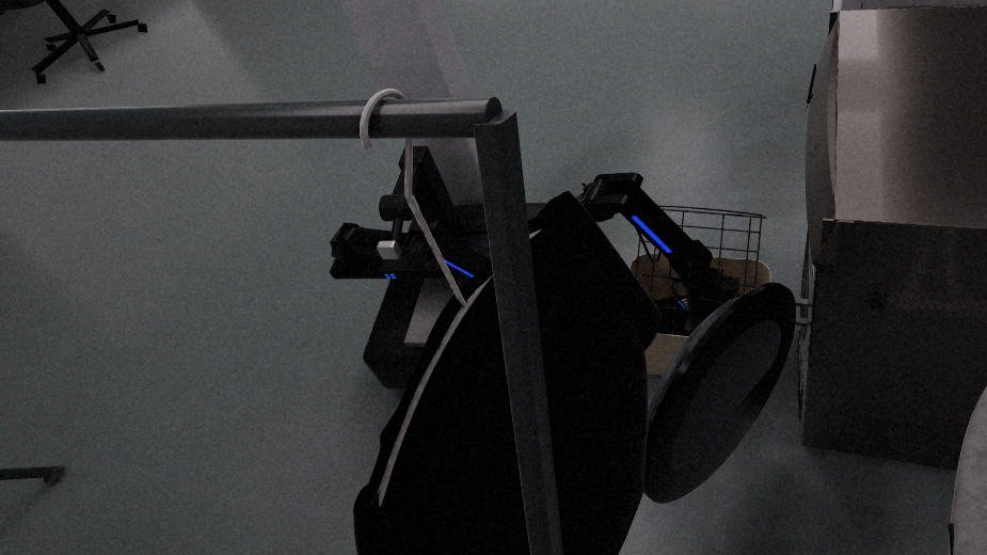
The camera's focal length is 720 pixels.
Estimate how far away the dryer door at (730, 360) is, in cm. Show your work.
Physical size ≈ 45.9 cm
Endpoints: (648, 498), (777, 282)
Apparent size = √((777 - 648)² + (498 - 282)²) = 252 px
Depth = focal length · physical size / apparent size = 720 · 45.9 / 252 = 131.1 cm
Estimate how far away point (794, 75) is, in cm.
267.9
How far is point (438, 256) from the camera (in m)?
0.633
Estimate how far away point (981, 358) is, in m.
1.297
